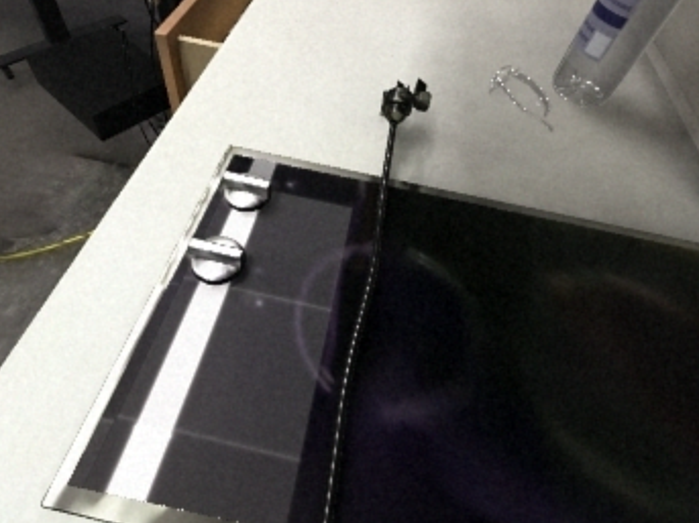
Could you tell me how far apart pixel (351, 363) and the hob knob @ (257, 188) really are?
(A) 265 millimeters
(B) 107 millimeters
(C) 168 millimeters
(C) 168 millimeters
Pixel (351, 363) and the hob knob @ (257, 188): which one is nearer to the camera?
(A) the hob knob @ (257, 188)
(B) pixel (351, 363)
(B) pixel (351, 363)
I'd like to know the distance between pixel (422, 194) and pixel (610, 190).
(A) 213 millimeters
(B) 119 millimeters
(A) 213 millimeters
